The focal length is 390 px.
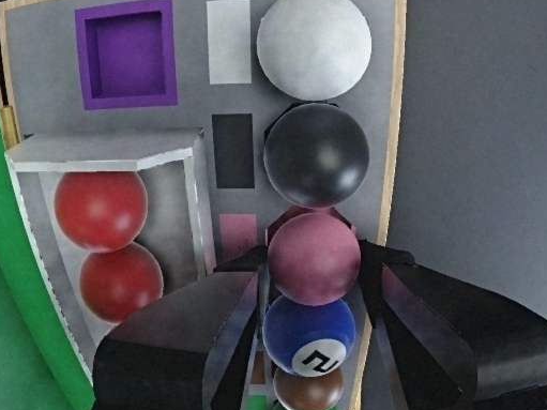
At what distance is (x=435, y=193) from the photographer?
162 mm

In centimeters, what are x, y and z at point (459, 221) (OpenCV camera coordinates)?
(8.8, 0.9, 16.9)

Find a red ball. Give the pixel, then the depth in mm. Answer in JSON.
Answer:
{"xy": [119, 208], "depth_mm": 101}

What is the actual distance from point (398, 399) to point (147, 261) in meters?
0.086

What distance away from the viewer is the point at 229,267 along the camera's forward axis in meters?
0.101

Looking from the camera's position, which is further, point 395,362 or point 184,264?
point 184,264

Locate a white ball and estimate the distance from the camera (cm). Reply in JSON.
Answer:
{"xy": [323, 60], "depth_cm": 8.2}

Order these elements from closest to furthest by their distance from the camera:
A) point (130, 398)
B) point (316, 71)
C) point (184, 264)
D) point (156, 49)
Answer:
point (130, 398)
point (316, 71)
point (156, 49)
point (184, 264)

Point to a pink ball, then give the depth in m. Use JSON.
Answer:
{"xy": [328, 271], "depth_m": 0.109}

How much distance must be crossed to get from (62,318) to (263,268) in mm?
88

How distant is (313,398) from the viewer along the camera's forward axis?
13.9cm

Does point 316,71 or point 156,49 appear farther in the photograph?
point 156,49

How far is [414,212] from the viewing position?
16.7 centimetres

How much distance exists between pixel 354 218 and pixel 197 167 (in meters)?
0.053

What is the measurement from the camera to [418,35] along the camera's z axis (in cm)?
13.2

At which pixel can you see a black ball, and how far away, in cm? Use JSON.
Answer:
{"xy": [301, 148], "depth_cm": 9.4}

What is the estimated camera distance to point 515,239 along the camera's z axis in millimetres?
173

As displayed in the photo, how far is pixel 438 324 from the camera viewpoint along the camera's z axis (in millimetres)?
67

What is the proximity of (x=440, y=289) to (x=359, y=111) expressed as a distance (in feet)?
0.183

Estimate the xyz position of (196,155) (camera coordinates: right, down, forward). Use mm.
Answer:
(-21, -13, 105)

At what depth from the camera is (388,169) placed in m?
0.117
